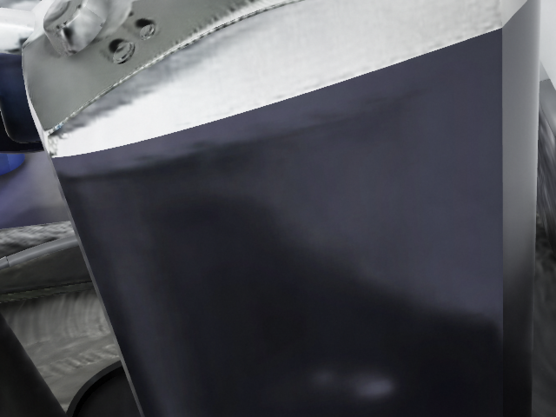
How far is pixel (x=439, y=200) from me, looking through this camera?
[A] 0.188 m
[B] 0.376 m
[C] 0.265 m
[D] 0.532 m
[D]

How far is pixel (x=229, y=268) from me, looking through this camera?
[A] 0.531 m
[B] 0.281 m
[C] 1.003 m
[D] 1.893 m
[A]

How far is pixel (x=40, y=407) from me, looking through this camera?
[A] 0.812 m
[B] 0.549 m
[B]

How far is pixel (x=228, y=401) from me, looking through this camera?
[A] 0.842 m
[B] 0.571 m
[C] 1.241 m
[B]

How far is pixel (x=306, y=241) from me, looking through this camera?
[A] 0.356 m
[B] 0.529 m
[B]

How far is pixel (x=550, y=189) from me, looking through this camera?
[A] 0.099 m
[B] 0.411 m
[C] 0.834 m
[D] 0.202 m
[C]

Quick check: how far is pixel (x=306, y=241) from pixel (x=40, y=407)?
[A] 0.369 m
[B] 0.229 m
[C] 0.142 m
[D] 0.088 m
[C]

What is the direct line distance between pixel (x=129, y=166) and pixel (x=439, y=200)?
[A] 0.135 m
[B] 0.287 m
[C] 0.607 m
[A]

